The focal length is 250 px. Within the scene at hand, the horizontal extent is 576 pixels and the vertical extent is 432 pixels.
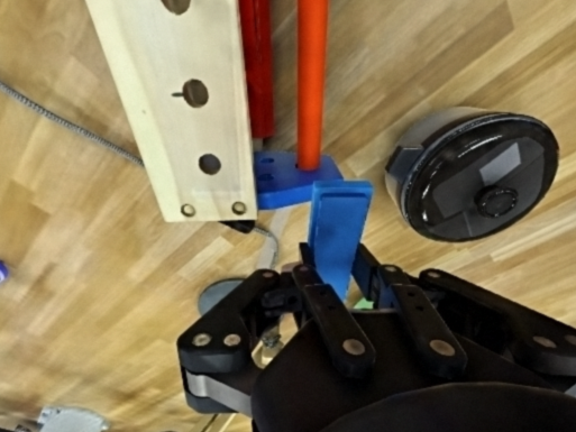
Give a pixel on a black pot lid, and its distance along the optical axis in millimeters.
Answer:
(508, 183), 224 millimeters

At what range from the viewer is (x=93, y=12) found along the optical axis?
120mm

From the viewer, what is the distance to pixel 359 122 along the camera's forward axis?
0.272m

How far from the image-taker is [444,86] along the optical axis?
25.9cm

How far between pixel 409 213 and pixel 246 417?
0.769m

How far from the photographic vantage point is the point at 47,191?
0.294 metres

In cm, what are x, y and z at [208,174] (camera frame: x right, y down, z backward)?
(-5.4, -2.6, -16.4)

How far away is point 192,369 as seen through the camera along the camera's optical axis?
0.073 m

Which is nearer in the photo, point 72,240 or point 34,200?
point 34,200

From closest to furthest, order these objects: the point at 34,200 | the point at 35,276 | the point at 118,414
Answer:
the point at 34,200, the point at 35,276, the point at 118,414

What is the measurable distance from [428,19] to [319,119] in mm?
134

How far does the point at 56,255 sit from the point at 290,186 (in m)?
0.384

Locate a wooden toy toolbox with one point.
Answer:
[184, 138]

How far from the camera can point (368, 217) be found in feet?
1.091

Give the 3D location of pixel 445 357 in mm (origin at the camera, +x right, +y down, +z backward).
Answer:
(42, 39, -68)

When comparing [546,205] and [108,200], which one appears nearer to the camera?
[108,200]

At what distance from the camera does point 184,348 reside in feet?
0.239

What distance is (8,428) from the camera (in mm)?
690

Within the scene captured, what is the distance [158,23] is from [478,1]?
0.254m
